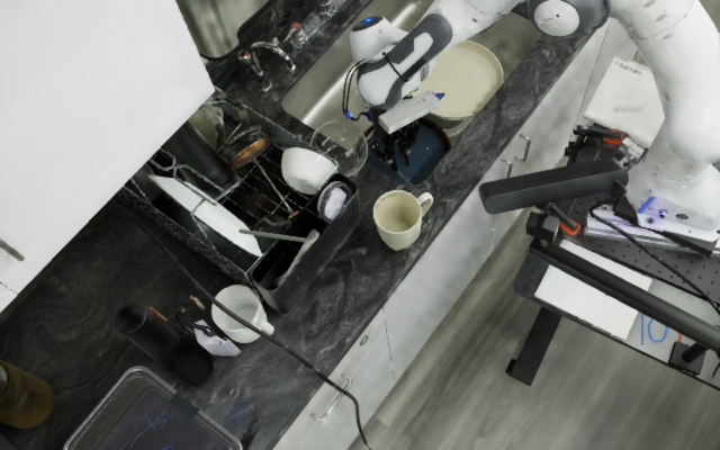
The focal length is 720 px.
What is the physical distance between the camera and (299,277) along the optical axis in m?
1.33

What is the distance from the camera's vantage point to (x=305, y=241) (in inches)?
50.16

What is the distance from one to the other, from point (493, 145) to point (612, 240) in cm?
32.6

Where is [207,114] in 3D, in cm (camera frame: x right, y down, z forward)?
(-28.8, -21.0, 135.3)

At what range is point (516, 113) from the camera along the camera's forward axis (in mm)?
1560

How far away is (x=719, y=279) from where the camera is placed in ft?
4.84

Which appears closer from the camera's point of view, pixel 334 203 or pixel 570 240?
pixel 334 203

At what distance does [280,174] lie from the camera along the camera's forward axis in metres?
1.53

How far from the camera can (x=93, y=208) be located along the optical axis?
39.51 inches

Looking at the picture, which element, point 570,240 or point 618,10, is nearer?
point 618,10

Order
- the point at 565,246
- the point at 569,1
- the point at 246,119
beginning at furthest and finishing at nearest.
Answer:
1. the point at 565,246
2. the point at 246,119
3. the point at 569,1

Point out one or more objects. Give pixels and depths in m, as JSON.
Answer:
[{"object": "copper disc", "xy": [248, 142], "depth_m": 1.370}, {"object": "white container", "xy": [294, 164], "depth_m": 1.347}]

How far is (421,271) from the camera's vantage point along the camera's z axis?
157.6cm

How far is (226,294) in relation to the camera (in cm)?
134.9

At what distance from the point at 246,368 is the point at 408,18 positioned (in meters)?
1.02

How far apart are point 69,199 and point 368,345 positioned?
2.538ft

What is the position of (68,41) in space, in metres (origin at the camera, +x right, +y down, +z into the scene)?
(-0.330, -0.208, 0.809)

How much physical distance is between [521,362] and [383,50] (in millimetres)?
1111
